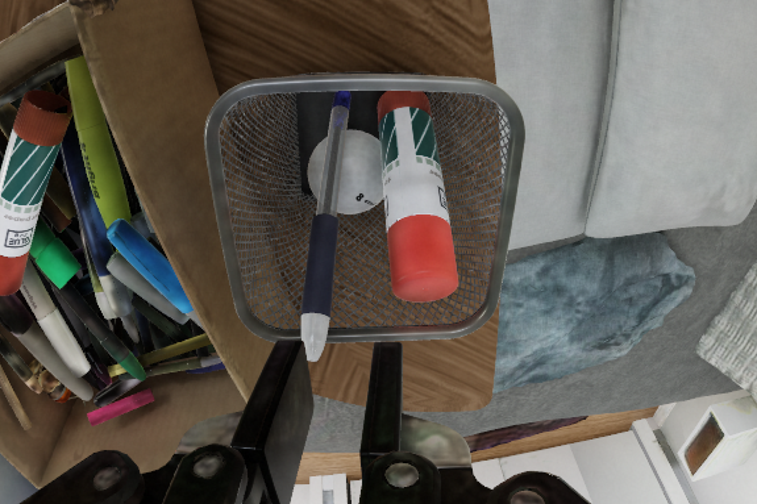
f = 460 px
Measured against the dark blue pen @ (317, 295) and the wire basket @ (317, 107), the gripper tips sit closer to the dark blue pen.
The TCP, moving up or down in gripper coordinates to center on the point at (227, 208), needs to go 3 centimetres up.
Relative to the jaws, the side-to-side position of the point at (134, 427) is 17 centimetres left.
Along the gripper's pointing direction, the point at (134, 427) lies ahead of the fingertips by 11 centimetres.
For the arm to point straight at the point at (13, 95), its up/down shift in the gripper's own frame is 9 centimetres up.
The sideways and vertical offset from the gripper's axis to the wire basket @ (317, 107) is 3 centimetres left and 6 centimetres up.
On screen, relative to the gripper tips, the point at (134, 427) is lower.
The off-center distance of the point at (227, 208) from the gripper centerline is 4 centimetres left.
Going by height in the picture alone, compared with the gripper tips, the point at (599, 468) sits lower.
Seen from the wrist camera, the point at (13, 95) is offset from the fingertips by 18 centimetres left.
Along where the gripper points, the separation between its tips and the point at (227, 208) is 5 centimetres.
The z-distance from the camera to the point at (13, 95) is 15 centimetres.
